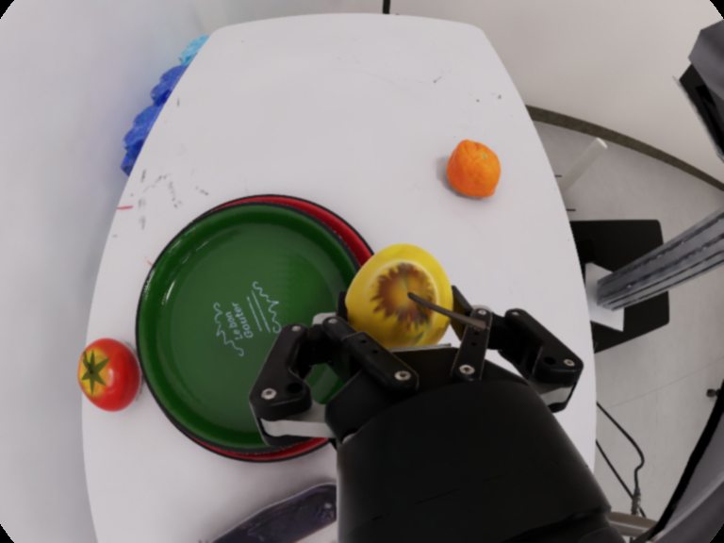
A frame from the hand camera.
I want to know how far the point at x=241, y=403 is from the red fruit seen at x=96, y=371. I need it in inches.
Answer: ~5.8 in.
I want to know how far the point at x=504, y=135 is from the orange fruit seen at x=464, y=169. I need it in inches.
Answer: ~5.7 in.
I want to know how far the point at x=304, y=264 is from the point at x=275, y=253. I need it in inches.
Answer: ~1.3 in.
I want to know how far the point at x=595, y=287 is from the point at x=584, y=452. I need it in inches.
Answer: ~26.5 in.
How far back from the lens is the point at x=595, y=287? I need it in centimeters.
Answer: ~71.0 cm.
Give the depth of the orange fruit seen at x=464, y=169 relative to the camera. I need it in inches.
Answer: ~11.4 in.
